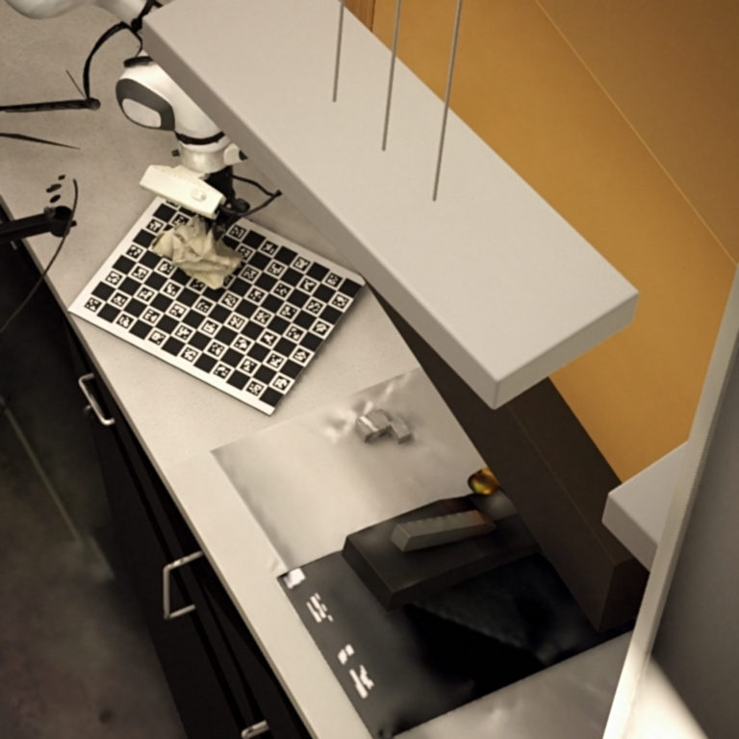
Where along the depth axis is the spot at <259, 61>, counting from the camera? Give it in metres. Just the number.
2.78
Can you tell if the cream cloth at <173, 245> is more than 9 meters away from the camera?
nope
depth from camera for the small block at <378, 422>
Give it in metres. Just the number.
4.34
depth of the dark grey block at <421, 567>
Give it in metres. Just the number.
4.08
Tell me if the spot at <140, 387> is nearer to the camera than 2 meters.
nope
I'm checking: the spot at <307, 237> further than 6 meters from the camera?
nope
